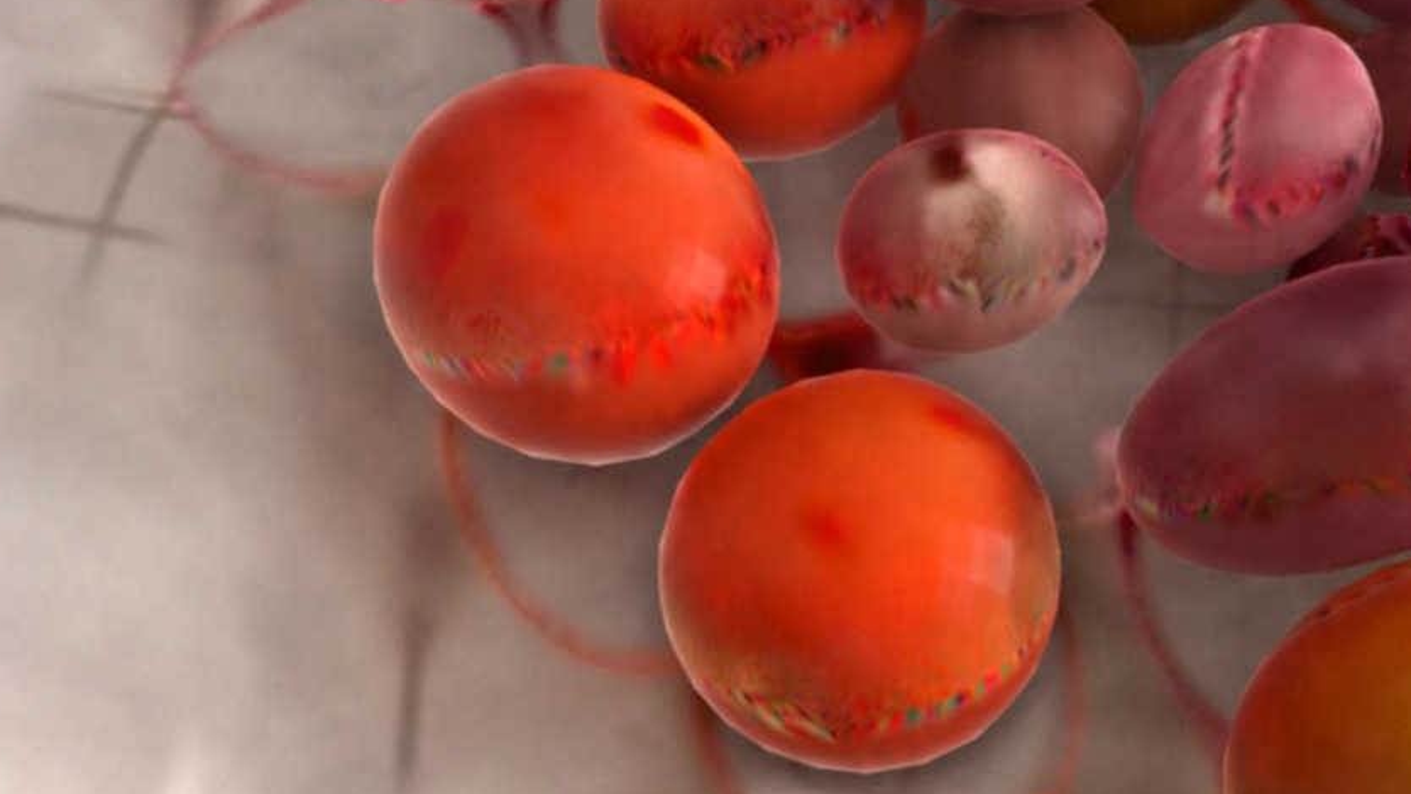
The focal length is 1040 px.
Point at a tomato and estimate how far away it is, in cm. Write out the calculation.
Pixel: (555, 249)
Edges: (412, 137), (740, 392)
Size in the image = √((740 - 412)² + (392 - 137)²) = 415 px
Actual size ≈ 4.6 cm
Distance from the camera = focal length · actual size / size in the image = 1040 · 4.6 / 415 = 11.5 cm
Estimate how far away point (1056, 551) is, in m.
0.118
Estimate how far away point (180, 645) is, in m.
0.127
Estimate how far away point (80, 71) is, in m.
0.154
